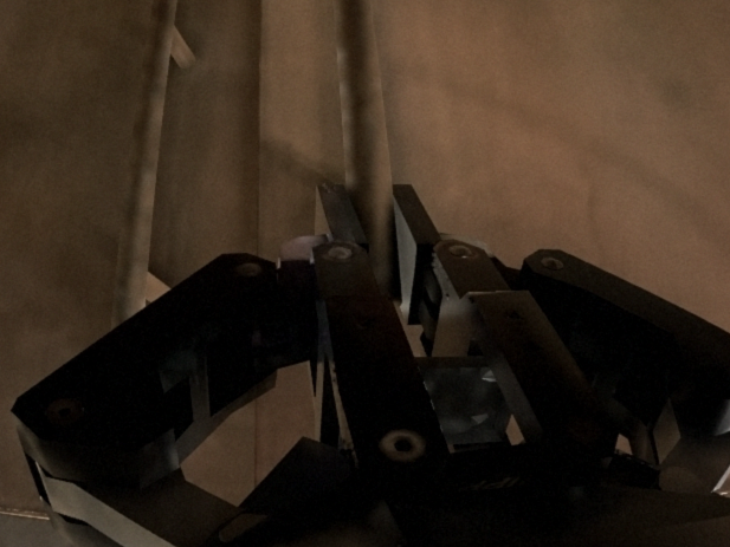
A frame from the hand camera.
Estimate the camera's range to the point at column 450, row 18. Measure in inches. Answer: About 8.7 in.
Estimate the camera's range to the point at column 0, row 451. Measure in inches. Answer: About 9.3 in.
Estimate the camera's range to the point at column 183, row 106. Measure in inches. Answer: About 11.2 in.
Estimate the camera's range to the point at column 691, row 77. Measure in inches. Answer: About 8.1 in.
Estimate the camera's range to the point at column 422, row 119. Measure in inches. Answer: About 8.1 in.
